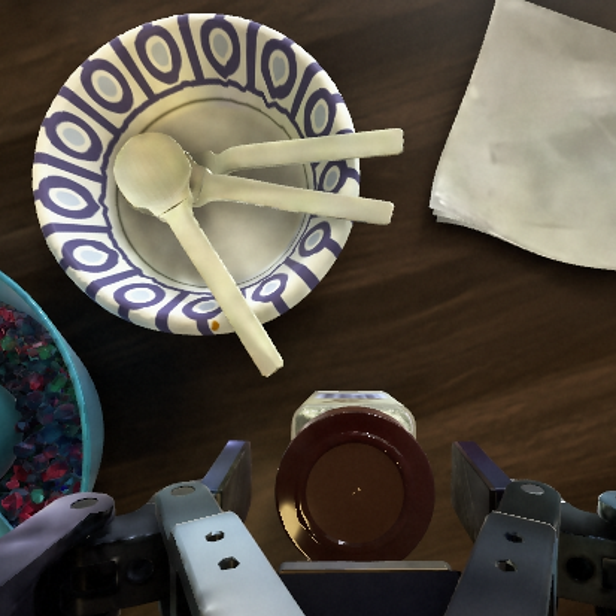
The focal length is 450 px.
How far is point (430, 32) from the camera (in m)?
0.25
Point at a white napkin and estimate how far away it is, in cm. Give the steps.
Pixel: (573, 152)
Edges: (534, 253), (607, 30)
Size in the image = √((607 - 534)² + (253 - 30)²) = 235 px
Real size ≈ 12.2 cm
Distance = focal length · real size / size in the image = 450 · 12.2 / 235 = 23.4 cm
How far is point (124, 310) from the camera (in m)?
0.20
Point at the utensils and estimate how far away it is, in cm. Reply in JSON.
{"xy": [161, 163], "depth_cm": 22.9}
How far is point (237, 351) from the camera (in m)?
0.24
